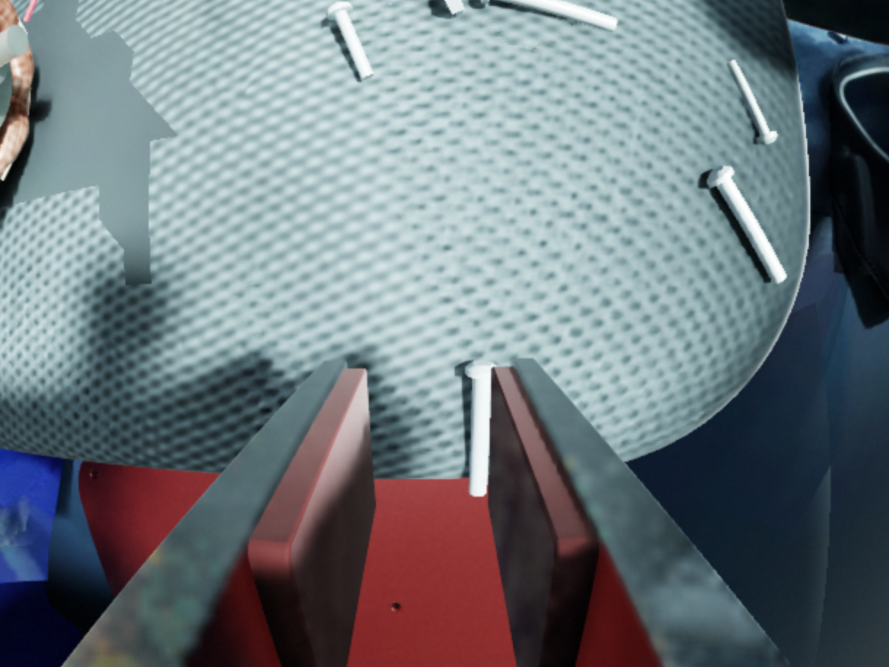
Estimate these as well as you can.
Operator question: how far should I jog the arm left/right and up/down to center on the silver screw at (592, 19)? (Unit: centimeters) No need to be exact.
Translate 4 cm to the right and 8 cm up.
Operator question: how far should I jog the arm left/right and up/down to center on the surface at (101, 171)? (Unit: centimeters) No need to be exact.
Translate 9 cm to the left and 5 cm up.
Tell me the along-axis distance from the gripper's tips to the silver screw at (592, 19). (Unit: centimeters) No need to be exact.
5 cm or so.
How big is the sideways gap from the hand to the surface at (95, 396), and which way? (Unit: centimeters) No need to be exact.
10 cm to the left to line up with the surface at (95, 396).
